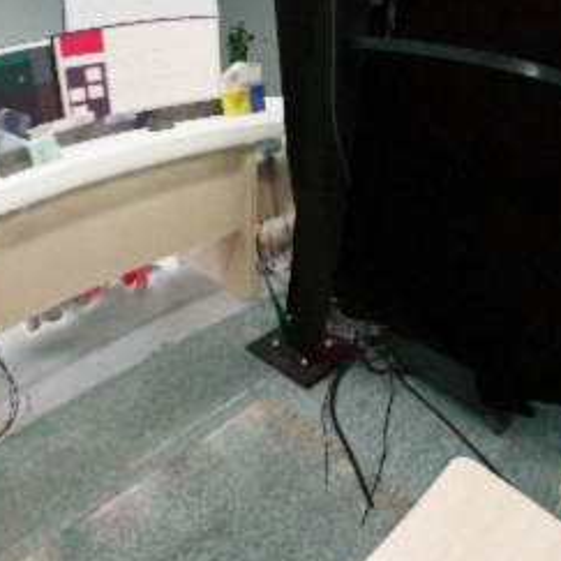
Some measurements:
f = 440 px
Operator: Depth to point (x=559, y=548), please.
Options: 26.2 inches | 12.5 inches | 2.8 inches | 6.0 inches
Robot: 12.5 inches
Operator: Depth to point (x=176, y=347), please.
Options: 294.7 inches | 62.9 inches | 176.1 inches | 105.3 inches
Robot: 62.9 inches
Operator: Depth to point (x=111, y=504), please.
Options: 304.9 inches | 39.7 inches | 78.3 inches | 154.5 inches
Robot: 39.7 inches
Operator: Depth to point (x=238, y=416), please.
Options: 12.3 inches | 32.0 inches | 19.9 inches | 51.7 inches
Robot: 51.7 inches
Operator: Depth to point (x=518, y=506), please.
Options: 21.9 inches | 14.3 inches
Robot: 14.3 inches
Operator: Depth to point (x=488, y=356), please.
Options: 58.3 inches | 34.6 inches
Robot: 58.3 inches
